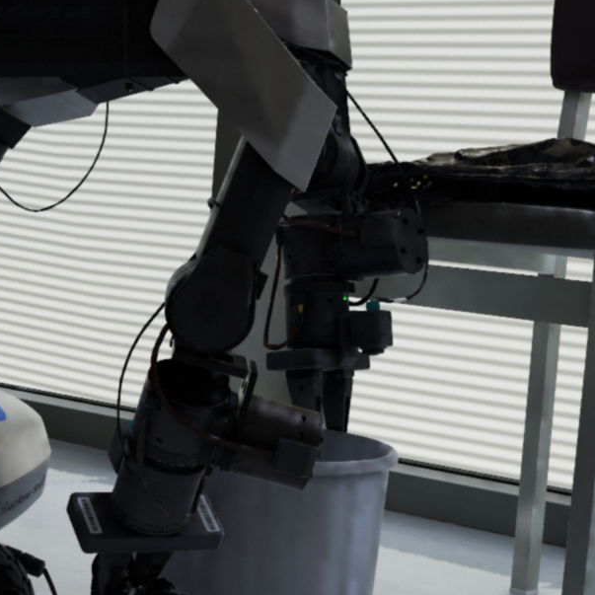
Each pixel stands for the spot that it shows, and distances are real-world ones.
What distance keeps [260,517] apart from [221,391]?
0.550 feet

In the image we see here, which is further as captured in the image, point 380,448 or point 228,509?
point 380,448

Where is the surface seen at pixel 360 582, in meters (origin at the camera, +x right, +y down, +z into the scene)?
(0.050, 0.225, 1.349)

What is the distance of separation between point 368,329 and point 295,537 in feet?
0.744

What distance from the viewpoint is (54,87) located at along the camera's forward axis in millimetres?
1688

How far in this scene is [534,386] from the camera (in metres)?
2.001

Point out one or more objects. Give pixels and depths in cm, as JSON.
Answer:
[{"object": "dark chair", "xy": [510, 228], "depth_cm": 154.5}]

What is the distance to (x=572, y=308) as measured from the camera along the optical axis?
1526mm

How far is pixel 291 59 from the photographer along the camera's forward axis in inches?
43.62

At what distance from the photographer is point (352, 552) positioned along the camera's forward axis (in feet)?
4.374

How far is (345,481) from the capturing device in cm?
131.6

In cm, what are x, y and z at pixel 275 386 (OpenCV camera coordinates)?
(-3.4, 14.0, 269.2)

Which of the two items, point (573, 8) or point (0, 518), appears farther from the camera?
point (573, 8)

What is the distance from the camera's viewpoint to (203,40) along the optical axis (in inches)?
43.12

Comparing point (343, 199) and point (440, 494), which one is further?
point (440, 494)

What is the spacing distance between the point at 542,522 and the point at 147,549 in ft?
2.979

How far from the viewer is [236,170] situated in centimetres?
112.5

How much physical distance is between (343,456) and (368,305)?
0.132 metres
